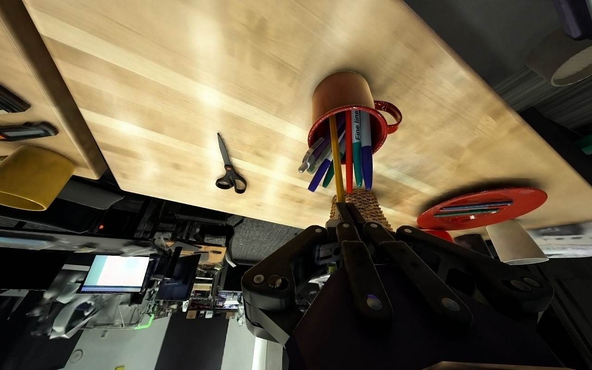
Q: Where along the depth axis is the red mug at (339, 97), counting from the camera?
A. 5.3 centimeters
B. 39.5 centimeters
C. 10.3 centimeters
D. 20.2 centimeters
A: D. 20.2 centimeters
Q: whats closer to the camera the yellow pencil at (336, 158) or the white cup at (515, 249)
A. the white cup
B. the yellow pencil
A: B. the yellow pencil
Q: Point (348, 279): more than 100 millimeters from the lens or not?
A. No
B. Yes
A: A. No
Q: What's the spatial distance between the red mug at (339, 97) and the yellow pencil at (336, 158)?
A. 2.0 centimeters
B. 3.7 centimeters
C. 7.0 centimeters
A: C. 7.0 centimeters
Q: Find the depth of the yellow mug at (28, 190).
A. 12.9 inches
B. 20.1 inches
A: A. 12.9 inches
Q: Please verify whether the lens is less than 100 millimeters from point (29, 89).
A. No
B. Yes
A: A. No
